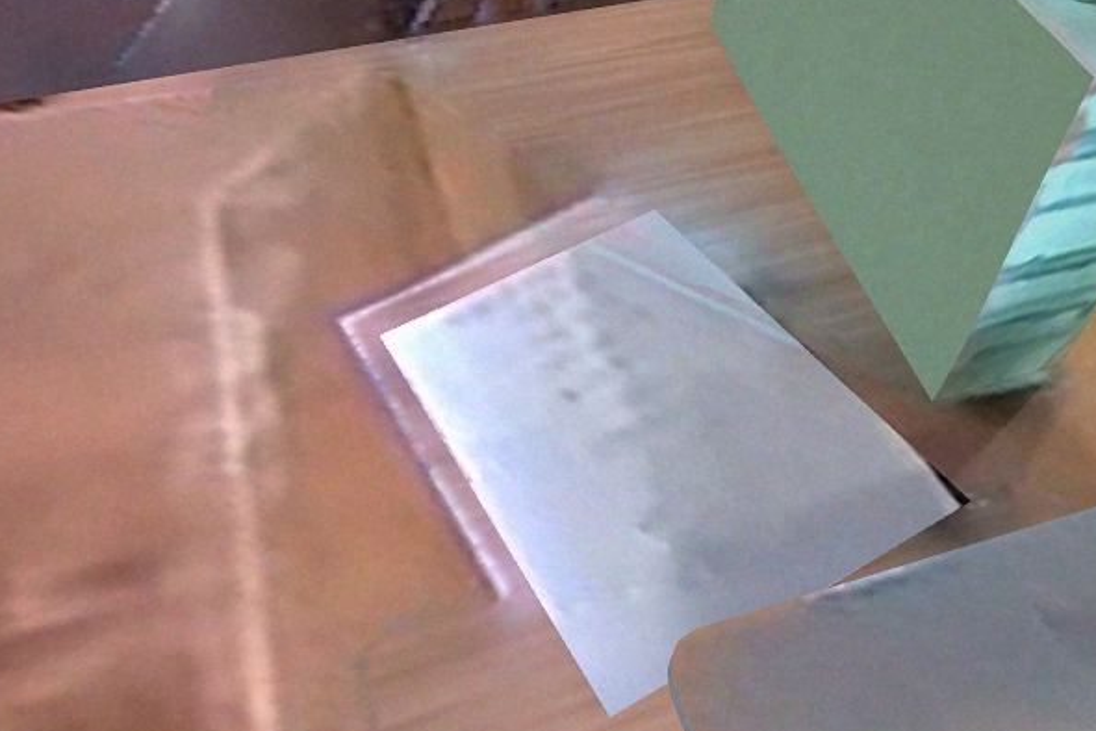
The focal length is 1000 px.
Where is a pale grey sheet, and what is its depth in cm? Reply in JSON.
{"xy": [696, 453], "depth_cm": 36.0}
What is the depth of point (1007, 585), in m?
0.272
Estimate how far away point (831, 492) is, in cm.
35.4
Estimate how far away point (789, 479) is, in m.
0.356
